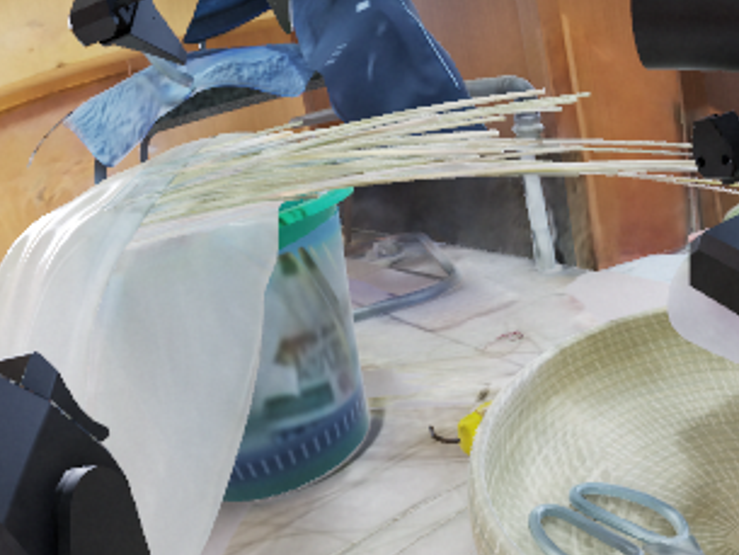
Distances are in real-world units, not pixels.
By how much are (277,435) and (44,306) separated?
0.750ft

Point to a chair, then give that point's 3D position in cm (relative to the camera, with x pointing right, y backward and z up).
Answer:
[267, 66], at (-14.3, -79.2, 27.6)

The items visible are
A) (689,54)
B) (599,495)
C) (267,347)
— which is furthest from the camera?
(267,347)

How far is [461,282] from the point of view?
101.0 cm

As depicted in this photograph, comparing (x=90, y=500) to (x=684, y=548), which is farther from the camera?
(x=684, y=548)

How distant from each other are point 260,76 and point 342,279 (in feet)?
1.14

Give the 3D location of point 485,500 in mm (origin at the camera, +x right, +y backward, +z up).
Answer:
(58, -306, -117)

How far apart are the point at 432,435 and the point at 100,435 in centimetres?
43.6

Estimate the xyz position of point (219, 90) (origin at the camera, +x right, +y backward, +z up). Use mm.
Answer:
(-230, -882, 272)

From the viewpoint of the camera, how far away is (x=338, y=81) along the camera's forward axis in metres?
0.73

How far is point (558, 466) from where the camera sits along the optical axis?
422 mm

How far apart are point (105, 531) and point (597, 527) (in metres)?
0.29

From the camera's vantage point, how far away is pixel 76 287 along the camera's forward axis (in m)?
0.42

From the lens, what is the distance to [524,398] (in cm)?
43.3

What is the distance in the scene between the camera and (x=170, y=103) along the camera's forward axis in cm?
79.9

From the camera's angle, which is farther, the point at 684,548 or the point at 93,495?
the point at 684,548

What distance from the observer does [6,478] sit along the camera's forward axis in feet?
0.48

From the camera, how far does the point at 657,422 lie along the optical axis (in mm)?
445
